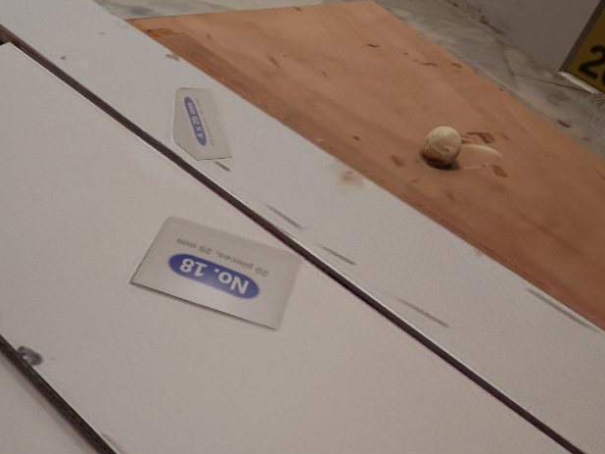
* **physical length of the white packet at (256,297):** 11.3 centimetres
* **further back: the white packet at (256,297) or the small packet at (190,120):** The small packet
